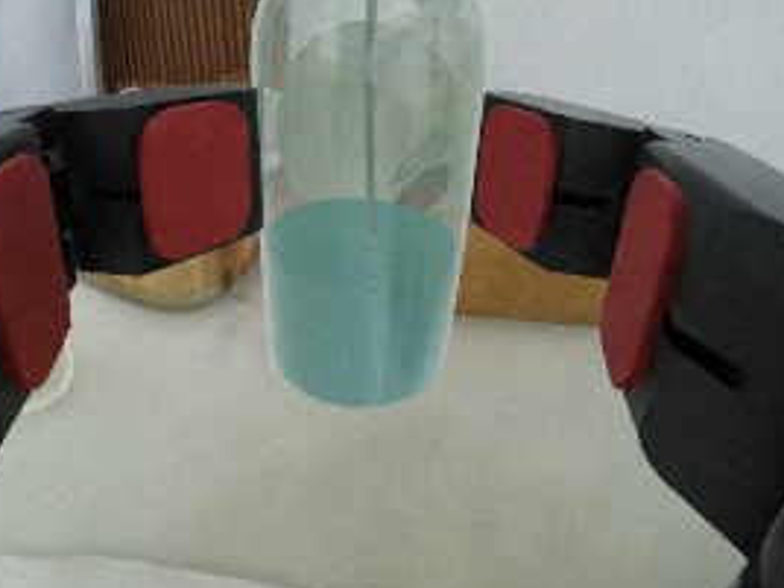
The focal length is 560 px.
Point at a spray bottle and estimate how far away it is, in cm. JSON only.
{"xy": [375, 112], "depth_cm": 11.3}
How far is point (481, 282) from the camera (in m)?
0.316
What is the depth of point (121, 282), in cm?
32.4
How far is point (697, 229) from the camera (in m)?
0.061
